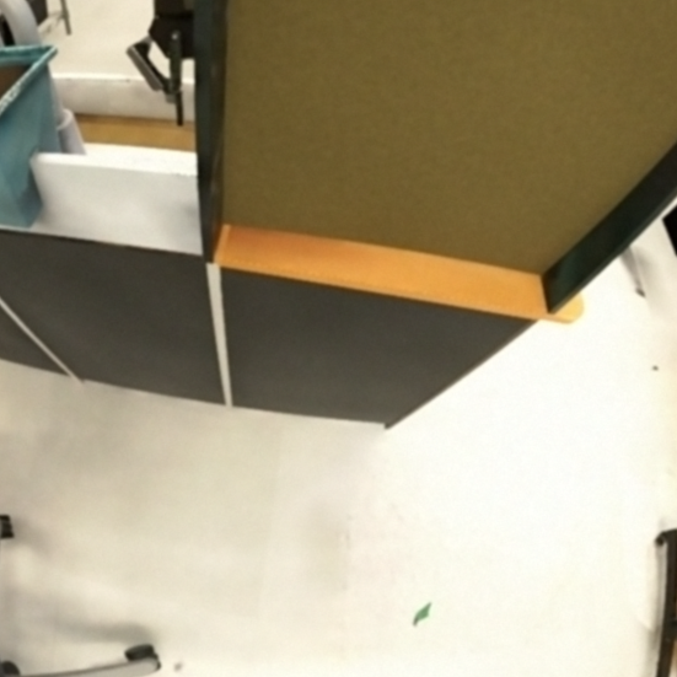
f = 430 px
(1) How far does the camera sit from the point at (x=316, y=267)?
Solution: The depth is 0.379 metres.
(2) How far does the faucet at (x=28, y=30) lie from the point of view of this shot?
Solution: Estimated at 0.207 metres.
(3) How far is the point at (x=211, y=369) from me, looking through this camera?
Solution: 0.643 metres or so.
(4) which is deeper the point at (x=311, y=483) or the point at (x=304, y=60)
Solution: The point at (x=311, y=483) is farther.
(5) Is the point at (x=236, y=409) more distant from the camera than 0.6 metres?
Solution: Yep.
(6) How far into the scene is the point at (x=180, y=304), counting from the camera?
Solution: Roughly 0.453 metres from the viewpoint.
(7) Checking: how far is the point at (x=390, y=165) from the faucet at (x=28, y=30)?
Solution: Around 0.306 metres.
